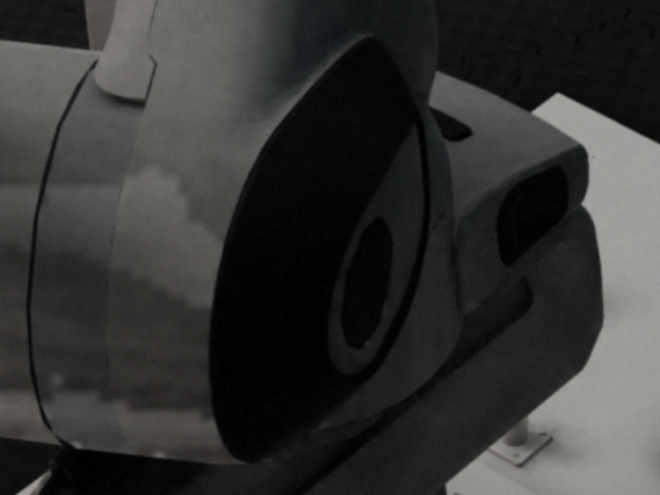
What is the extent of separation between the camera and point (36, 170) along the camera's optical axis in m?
1.158

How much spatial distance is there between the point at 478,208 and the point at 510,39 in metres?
0.374

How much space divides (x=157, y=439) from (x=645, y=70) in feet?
1.674

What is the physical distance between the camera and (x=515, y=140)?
4.364ft

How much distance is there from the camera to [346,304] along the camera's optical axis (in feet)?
3.846

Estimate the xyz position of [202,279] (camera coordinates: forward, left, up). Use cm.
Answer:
(114.5, 2.9, -0.7)

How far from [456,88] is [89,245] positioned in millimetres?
226

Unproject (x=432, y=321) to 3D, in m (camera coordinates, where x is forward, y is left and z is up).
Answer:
(1.290, -0.027, -0.019)

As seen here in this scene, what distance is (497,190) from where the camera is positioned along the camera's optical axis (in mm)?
1307

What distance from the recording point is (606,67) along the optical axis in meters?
1.653

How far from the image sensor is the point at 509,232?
1.317 metres

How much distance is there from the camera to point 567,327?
4.559 ft

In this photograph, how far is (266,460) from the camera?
4.278 feet

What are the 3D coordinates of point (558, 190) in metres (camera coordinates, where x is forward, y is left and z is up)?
(1.331, -0.061, 0.015)

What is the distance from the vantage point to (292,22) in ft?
3.867
